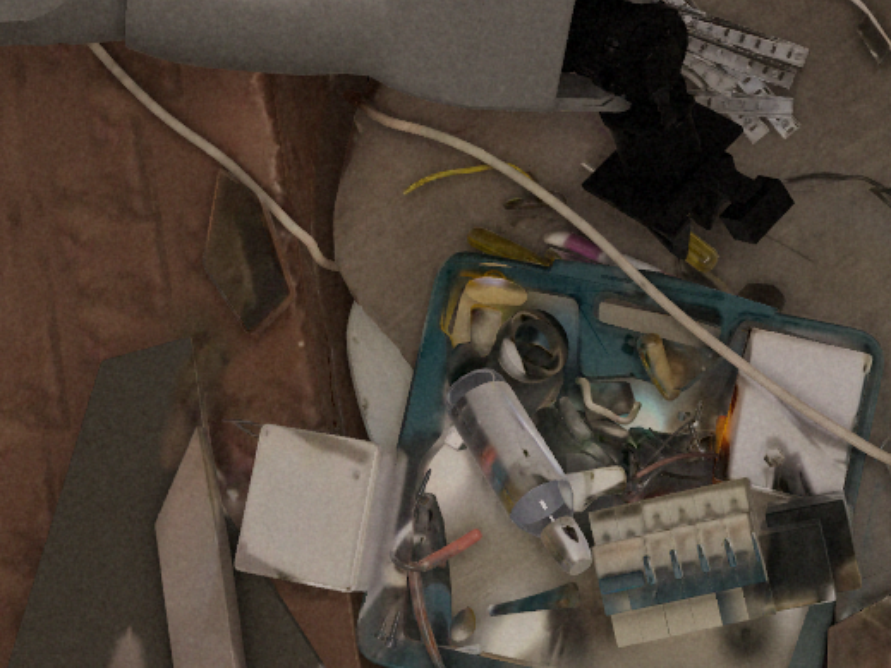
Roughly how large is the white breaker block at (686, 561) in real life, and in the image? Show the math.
Actual span ≈ 11.5 cm
Endpoints: (597, 582), (760, 545)
Span in the image = sqrt((760 - 597)^2 + (582 - 545)^2) = 167 px
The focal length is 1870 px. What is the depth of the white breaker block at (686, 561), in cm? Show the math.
Distance = focal length * actual span / span in the image = 1870 * 11.5 / 167 = 128.8 cm
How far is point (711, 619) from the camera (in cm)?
130.1
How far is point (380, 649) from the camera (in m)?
1.387
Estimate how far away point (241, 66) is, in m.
1.177
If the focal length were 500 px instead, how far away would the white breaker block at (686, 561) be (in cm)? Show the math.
Distance = focal length * actual span / span in the image = 500 * 11.5 / 167 = 34.4 cm
